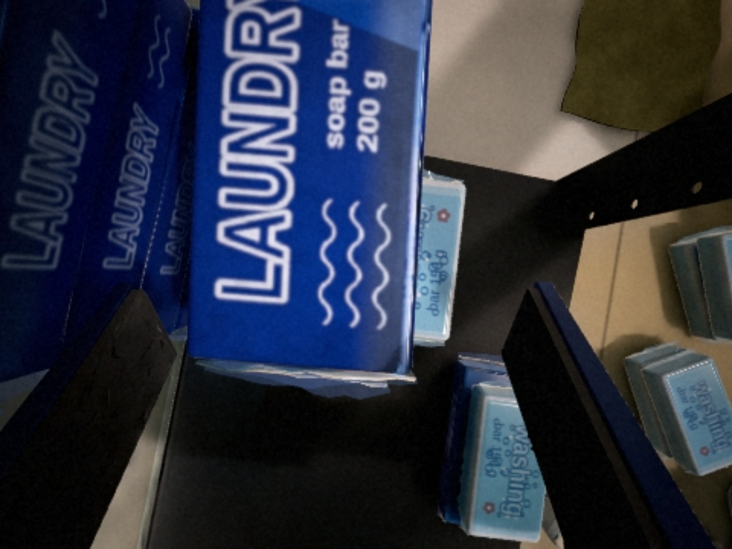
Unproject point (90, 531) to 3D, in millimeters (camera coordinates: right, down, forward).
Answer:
(-51, 47, 69)

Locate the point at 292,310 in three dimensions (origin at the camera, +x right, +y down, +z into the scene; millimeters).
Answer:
(-20, 10, 101)

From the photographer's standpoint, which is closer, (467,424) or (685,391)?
(467,424)

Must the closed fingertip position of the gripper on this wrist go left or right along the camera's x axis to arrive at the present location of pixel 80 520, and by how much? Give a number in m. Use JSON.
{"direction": "left", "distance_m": 0.044}

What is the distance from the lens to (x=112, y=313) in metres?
0.079

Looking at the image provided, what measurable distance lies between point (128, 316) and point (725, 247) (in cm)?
44.9

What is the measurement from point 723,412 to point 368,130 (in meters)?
0.422

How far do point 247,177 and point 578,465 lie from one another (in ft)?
0.317

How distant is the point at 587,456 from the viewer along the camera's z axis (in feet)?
0.206

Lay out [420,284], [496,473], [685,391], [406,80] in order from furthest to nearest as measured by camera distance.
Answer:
1. [685,391]
2. [496,473]
3. [420,284]
4. [406,80]

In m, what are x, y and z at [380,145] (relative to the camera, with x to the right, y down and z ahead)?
(0.004, -0.034, 0.100)

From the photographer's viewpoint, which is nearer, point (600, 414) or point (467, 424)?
point (600, 414)

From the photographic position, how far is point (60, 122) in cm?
8.1

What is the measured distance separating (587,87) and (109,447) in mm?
476

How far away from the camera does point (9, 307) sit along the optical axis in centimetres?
7.9

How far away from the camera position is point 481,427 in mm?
255

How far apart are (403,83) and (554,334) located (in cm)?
7.3

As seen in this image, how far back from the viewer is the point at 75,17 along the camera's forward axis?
0.079m

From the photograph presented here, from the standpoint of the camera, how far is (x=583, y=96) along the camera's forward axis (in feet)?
1.271

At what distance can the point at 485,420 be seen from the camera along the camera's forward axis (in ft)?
0.832

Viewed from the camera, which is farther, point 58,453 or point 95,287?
point 95,287

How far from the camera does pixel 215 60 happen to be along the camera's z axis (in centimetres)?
9.9

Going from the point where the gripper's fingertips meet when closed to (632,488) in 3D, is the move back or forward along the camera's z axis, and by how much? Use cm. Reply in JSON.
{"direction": "back", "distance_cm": 4.0}

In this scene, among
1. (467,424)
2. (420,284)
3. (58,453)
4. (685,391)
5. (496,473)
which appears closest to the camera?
(58,453)

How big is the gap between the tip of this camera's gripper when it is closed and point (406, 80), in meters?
0.066

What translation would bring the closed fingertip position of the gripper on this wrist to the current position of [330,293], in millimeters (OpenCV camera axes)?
(-2, -7, 6)

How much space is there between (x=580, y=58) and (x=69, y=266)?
1.535ft
